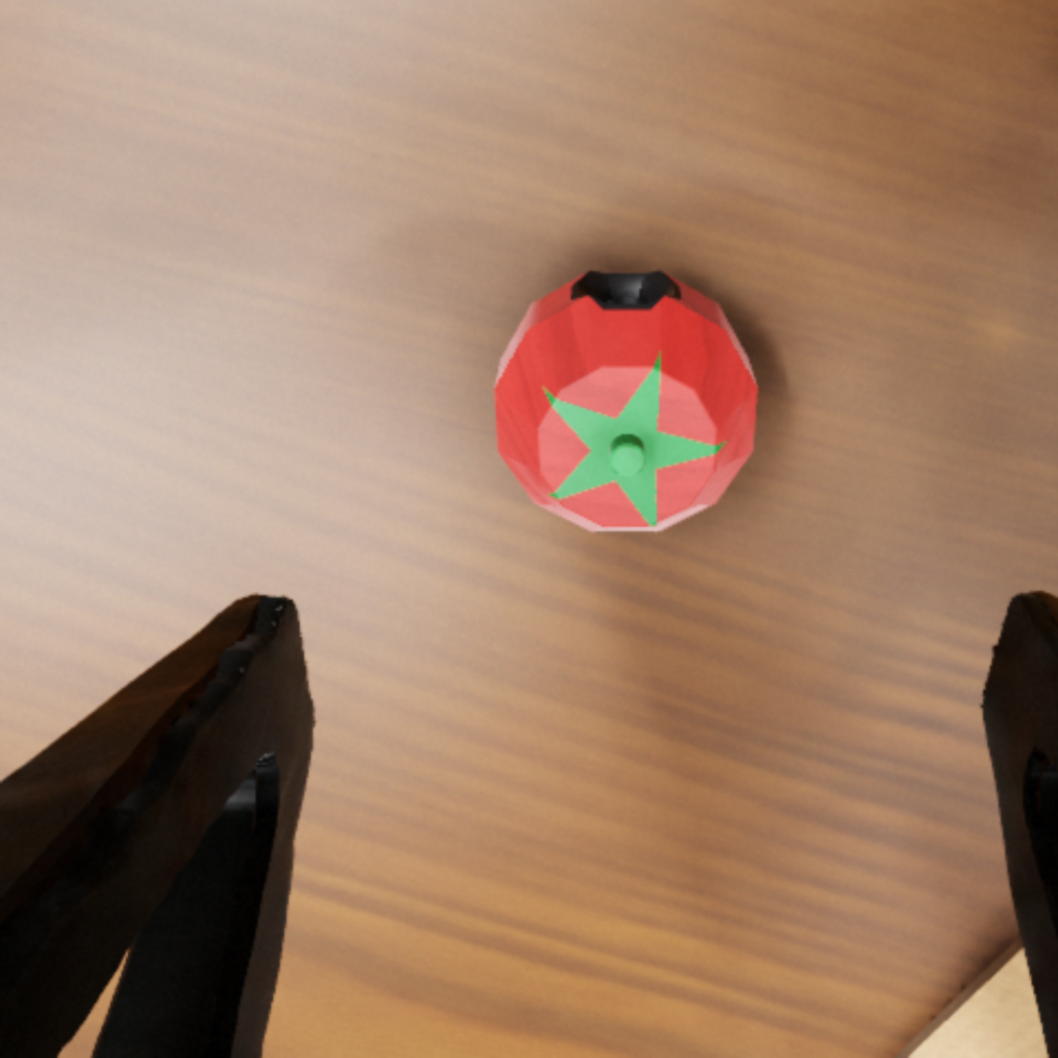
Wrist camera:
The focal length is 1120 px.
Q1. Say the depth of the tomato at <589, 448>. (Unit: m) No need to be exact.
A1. Approximately 0.14 m.

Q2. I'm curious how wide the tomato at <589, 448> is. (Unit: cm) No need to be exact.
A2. Best guess: 3 cm.

